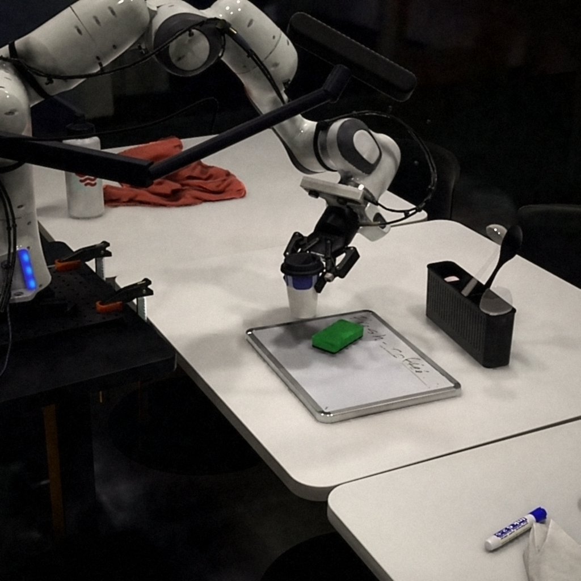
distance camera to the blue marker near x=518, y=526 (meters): 1.5
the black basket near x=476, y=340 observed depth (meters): 2.0
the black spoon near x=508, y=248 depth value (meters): 2.0
